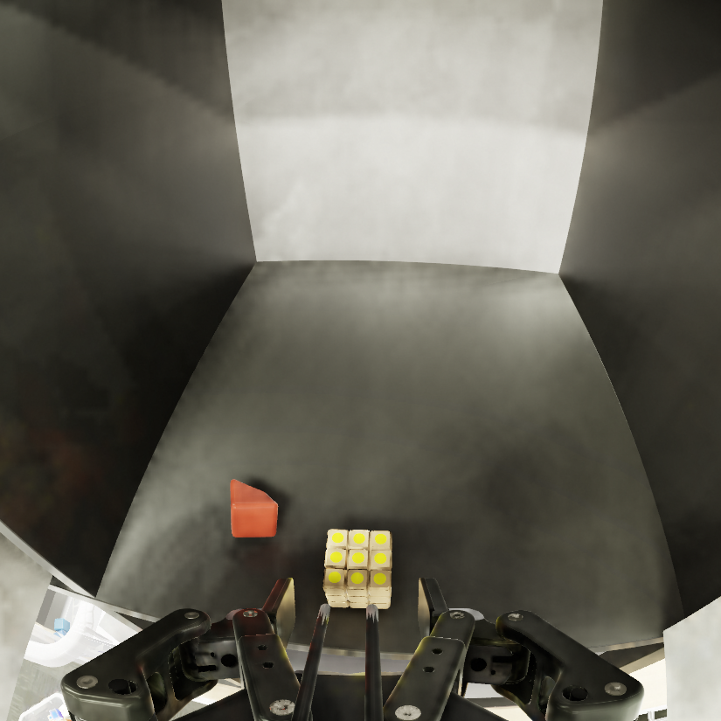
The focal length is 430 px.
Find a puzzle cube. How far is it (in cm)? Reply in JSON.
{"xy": [358, 554], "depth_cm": 19.1}
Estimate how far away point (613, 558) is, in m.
0.211
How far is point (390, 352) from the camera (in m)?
0.339
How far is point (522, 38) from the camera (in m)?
0.264
